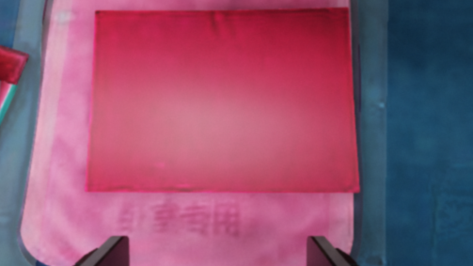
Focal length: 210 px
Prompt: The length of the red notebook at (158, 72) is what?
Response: 22.0 centimetres.

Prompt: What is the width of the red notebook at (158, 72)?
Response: 15.5 centimetres.

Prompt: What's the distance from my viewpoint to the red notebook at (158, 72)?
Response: 17.5 centimetres.

